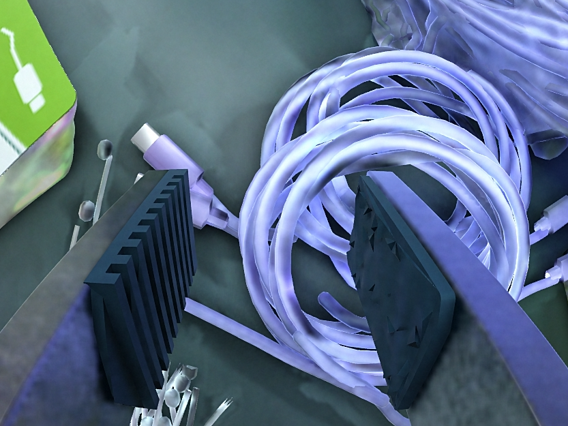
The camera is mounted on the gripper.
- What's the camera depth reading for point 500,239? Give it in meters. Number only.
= 0.086
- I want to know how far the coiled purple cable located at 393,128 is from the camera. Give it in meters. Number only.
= 0.086
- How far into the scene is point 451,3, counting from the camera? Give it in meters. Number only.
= 0.091
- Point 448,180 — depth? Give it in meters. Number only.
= 0.091
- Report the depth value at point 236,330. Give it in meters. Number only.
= 0.097
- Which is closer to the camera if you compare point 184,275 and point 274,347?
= point 184,275
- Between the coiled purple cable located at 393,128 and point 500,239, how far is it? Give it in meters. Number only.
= 0.044
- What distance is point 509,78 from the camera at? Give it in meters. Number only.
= 0.096
